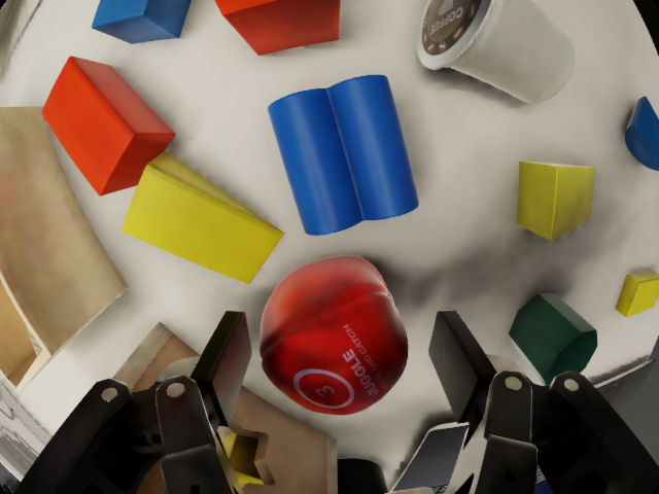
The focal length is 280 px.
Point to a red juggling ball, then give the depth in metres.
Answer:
[349, 309], 0.079 metres

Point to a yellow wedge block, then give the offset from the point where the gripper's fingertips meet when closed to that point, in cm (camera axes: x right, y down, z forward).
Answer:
(563, 188), offset (9.0, -5.4, -2.5)

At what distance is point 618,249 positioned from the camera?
4.60 inches

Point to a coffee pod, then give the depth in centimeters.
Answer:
(507,60), 6.0 centimeters

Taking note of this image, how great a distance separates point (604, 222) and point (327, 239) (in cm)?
16.9

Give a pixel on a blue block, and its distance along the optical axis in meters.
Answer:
(331, 169), 0.071 meters

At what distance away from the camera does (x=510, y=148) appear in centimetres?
10.1

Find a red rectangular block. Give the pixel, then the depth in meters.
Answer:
[92, 100], 0.066 meters

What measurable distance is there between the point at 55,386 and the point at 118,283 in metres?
0.231

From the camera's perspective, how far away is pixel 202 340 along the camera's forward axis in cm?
13.4

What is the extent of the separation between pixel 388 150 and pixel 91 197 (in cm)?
14.5

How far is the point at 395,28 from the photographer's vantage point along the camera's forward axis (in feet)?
0.281

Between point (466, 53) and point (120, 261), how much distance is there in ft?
0.568

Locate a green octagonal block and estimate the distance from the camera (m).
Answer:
[545, 344], 0.101 m

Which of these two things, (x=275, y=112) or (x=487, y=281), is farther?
(x=487, y=281)

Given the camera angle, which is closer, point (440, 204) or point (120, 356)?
point (440, 204)

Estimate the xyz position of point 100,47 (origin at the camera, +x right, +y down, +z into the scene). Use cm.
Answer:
(-11.6, -10.1, 8.1)

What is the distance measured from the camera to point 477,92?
0.094m

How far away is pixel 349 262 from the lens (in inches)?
4.09

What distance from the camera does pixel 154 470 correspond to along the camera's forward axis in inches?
2.72

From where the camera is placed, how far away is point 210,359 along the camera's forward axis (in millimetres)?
71

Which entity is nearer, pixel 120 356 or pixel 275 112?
pixel 275 112

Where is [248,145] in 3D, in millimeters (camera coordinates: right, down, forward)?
(-32, -40, 102)
